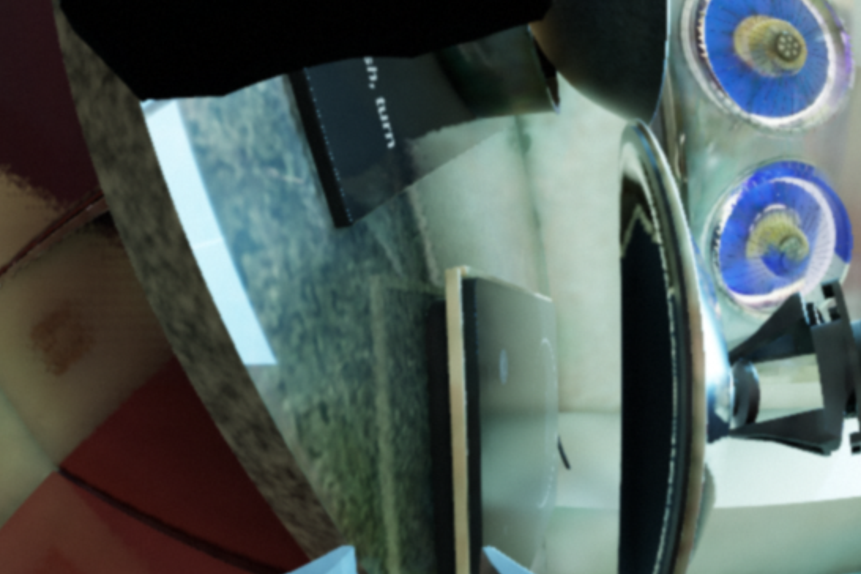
What forward advance puts the fingertips level with the black induction cooker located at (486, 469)?
(A) 4 inches
(B) 6 inches
(B) 6 inches
how much to move the arm left or right and up or down so it lines up with pixel (342, 87)
(A) 1 inch to the right, then 6 inches up
(B) 1 inch to the left, then 6 inches up
(C) 1 inch to the left, then 6 inches down
(D) 1 inch to the right, then 6 inches down
(B) 1 inch to the left, then 6 inches up
Relative to the TCP, is the black induction cooker off to the right?
(A) No
(B) Yes
(B) Yes
how far is pixel (342, 87) in front of gripper along the direction its pointing
No need to be exact.
3 inches
